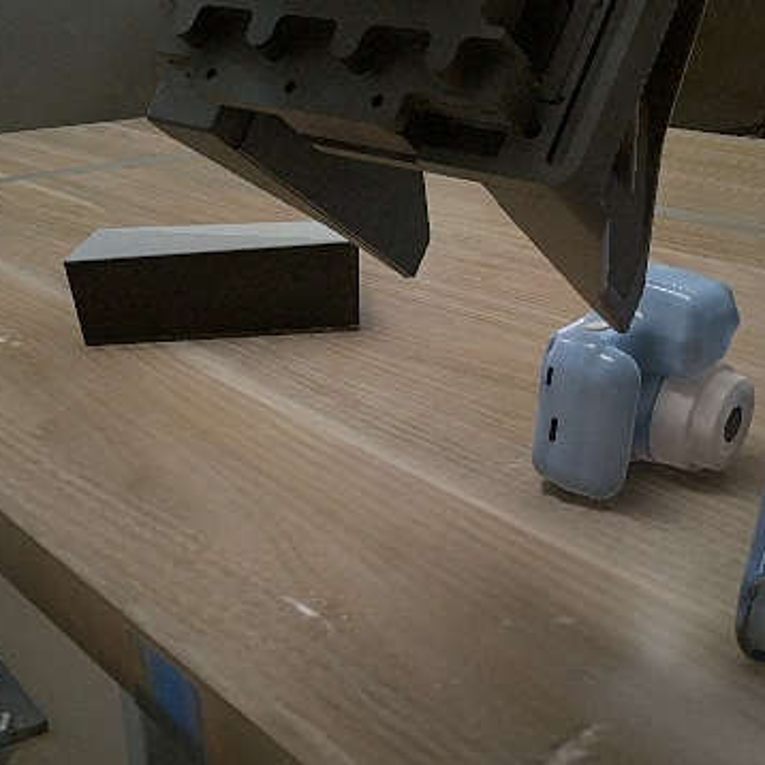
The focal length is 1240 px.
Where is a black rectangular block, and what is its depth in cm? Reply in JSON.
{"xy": [122, 285], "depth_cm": 51.3}
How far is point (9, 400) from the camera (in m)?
0.46
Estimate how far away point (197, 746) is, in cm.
29.3
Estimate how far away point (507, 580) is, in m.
0.33
